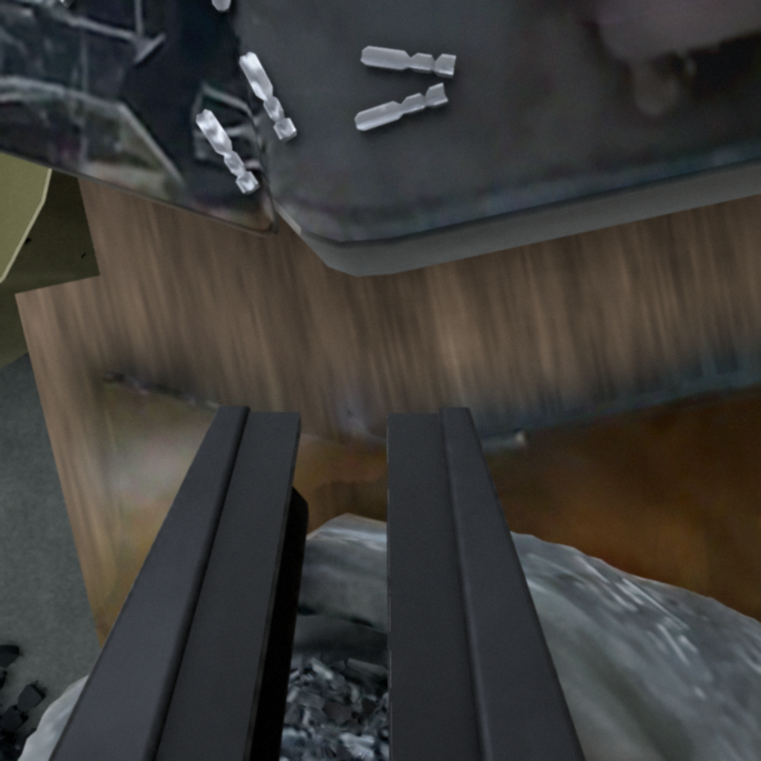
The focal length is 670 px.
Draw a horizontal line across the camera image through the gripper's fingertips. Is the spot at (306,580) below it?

Yes

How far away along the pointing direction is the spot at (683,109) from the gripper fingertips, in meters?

~0.050 m

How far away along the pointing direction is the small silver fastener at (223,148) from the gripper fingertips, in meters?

~0.046 m

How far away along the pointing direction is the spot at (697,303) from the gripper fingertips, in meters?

~0.088 m

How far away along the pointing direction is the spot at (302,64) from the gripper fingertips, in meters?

~0.056 m

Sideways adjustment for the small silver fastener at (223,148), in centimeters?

2.3 cm left

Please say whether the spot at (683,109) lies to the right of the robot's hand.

Yes

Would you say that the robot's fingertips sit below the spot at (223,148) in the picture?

Yes

